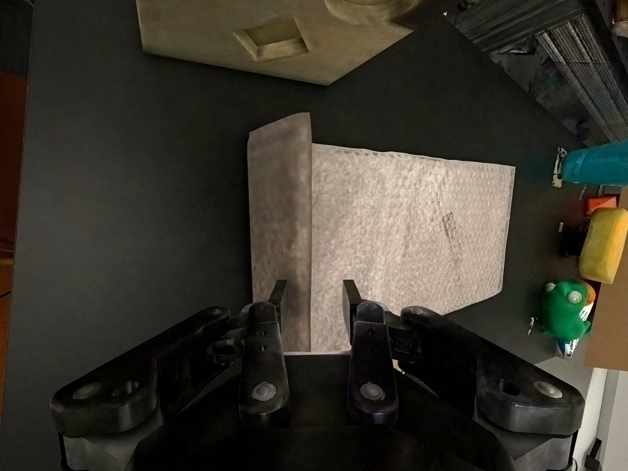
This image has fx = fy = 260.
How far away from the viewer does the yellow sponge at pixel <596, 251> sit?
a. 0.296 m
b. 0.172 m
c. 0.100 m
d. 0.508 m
d
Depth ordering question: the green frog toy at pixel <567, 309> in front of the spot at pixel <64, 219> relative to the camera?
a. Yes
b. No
b
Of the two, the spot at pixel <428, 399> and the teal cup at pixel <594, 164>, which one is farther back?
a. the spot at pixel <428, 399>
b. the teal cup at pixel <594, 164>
b
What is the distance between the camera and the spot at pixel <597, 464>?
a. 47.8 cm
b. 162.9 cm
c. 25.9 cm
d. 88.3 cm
d
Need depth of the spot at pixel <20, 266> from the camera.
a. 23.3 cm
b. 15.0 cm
b
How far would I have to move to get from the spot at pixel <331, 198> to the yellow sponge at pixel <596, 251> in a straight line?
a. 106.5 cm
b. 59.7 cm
b
